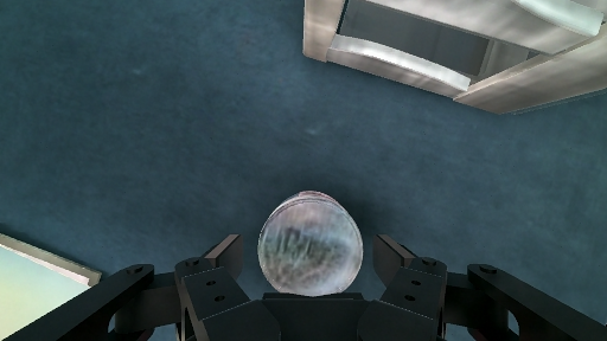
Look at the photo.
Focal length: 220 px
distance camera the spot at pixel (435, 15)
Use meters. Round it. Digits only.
0.09
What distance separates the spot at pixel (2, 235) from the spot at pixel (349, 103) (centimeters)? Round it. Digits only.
27
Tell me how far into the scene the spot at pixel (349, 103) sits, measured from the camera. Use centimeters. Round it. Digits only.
16
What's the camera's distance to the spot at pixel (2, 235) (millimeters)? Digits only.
159
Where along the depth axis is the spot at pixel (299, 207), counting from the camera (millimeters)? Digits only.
121
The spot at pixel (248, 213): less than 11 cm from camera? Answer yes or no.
No
